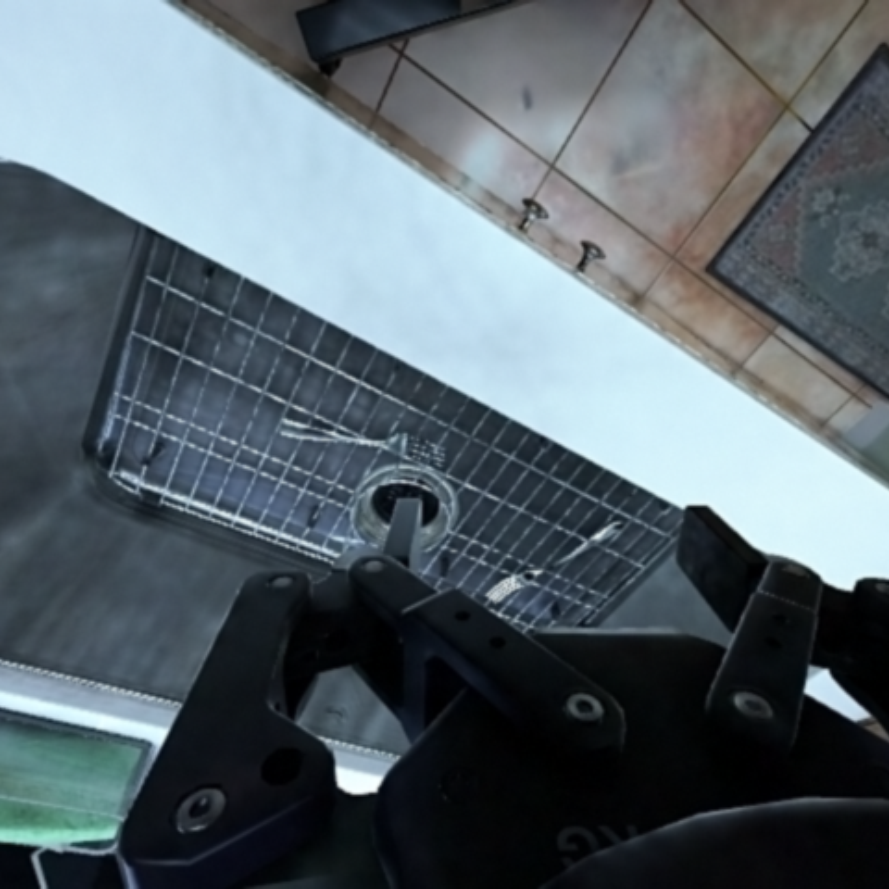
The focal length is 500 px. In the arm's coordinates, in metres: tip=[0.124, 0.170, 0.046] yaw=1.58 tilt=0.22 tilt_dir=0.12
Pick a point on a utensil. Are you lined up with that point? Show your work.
Utensil: pixel (304, 430)
Going straight down, the gripper lands at: (507, 365)
Offset right in the image ≈ -0.185 m
Offset up in the image ≈ -0.167 m
Image right, in the arm's axes = (cos(yaw), sin(yaw)) = (cos(1.58), sin(1.58)) = (-0.009, 1.000)
Image up, in the arm's axes = (-sin(yaw), cos(yaw)) = (-1.000, -0.009)
Move = offset right * image right + offset up * image up = -0.185 * (-0.009, 1.000) + (-0.167) * (-1.000, -0.009) = (0.169, -0.183) m
Target = tip + move = (0.124, 0.170) + (0.169, -0.183) = (0.293, -0.013) m
Distance to move = sqrt(0.169^2 + (-0.183)^2) = 0.249 m
Lined up (within 0.02 m)? 0.249 >= 0.02, so no
